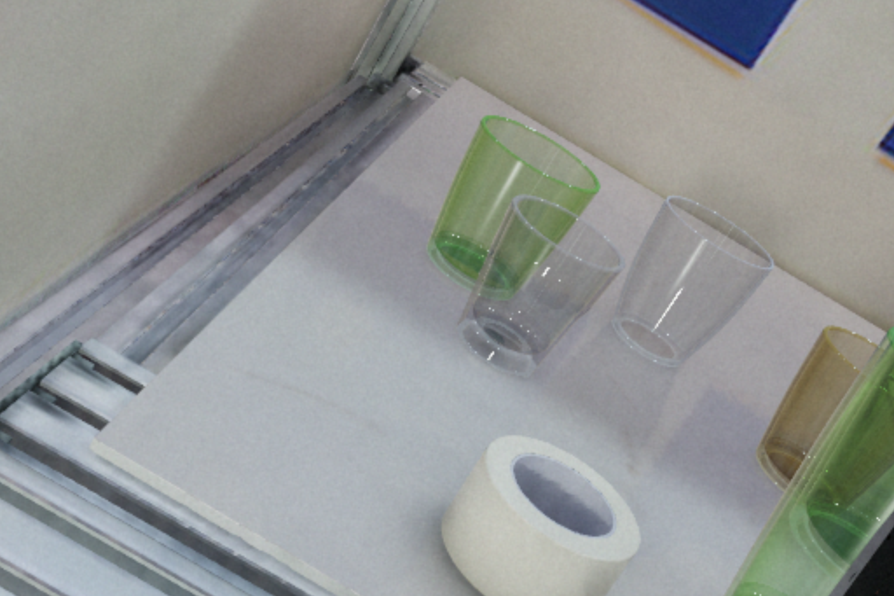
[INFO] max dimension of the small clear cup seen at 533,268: 9 cm
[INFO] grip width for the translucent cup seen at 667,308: 7 cm
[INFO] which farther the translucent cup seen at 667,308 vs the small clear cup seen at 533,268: the translucent cup
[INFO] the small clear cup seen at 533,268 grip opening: 5 cm
